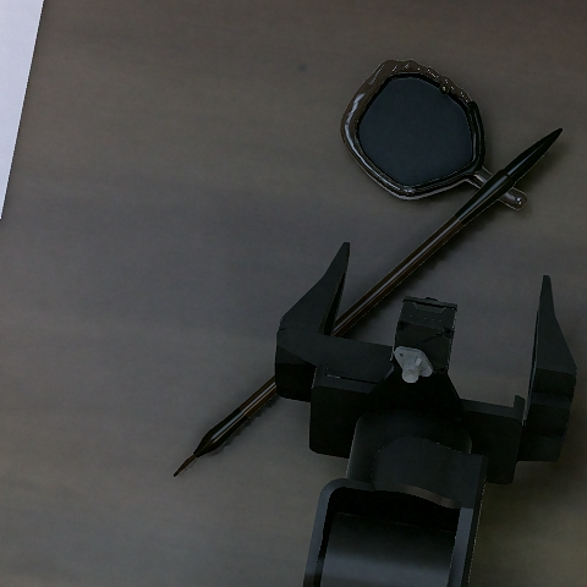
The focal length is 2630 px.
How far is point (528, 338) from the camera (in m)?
1.388
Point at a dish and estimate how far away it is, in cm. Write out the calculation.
Pixel: (394, 146)
Edges: (342, 140), (480, 115)
Size in pixels = sqrt((480 - 342)^2 + (140 - 115)^2) = 140 px
Actual size ≈ 7.4 cm
Depth = focal length * actual size / size in pixels = 2630 * 7.4 / 140 = 139.0 cm
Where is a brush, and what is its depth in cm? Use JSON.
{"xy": [366, 303], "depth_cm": 137.3}
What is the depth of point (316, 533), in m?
1.219
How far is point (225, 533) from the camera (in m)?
1.369
